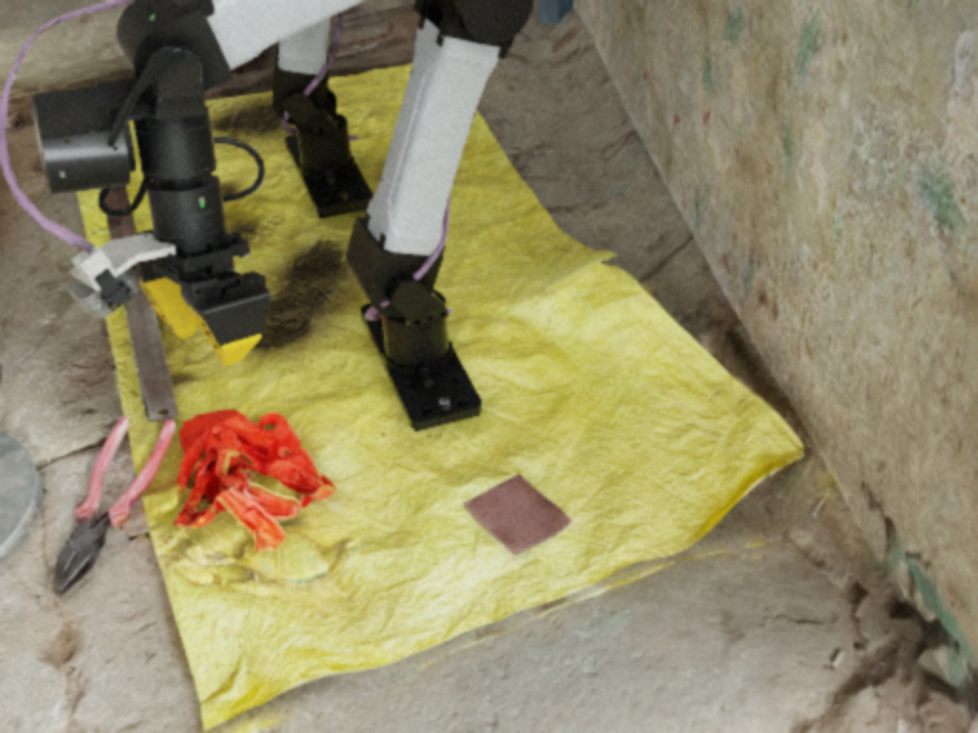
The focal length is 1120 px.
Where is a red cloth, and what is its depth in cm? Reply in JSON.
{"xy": [262, 508], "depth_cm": 93.2}
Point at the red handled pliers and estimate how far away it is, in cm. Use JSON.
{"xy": [92, 531], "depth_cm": 96.3}
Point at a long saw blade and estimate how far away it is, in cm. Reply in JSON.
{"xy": [153, 376], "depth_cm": 111.9}
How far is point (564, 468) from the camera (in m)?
0.990
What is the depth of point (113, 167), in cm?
83.4
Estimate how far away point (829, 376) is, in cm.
92.1
